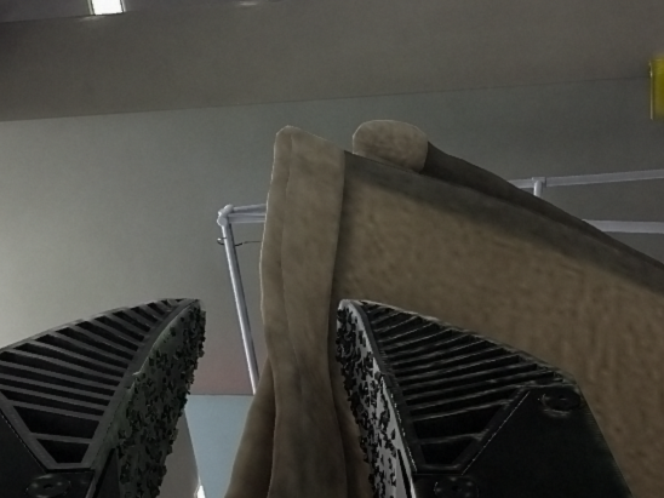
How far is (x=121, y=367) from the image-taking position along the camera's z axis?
0.527ft

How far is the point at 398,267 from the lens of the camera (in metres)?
0.235

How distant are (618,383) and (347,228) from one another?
0.227 feet

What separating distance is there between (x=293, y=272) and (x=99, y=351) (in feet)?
0.187

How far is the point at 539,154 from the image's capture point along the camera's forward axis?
2100 mm

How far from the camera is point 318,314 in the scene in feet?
0.703

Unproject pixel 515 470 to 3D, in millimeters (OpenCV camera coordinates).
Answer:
(22, 27, 136)

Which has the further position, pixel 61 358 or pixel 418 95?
pixel 418 95

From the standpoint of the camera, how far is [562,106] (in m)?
2.048

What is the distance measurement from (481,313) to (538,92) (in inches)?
73.15

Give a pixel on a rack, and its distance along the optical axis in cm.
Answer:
(232, 216), 200.2 cm

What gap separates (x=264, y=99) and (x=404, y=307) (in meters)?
1.963

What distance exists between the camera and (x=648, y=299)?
264mm

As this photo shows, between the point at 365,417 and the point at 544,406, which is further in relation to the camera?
the point at 365,417

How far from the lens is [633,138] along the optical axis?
2053 millimetres

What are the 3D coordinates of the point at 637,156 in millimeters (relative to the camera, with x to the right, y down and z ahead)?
(559, -168, 2067)

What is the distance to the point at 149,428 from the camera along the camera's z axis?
6.53 inches

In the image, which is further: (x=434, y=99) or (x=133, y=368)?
(x=434, y=99)
